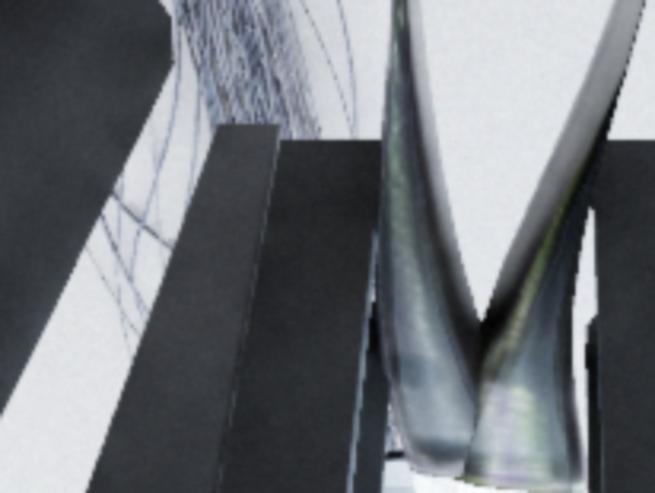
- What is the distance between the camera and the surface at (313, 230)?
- 5.1 in or so.
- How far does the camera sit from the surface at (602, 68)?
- I'd say 5.1 in.
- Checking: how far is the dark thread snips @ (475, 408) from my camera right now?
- That's 5.8 in.
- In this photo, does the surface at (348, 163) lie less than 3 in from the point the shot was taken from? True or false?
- False.
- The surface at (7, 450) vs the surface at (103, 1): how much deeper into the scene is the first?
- Something like 8.3 in.
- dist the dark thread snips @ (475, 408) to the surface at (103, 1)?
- Somewhere around 2.2 in.
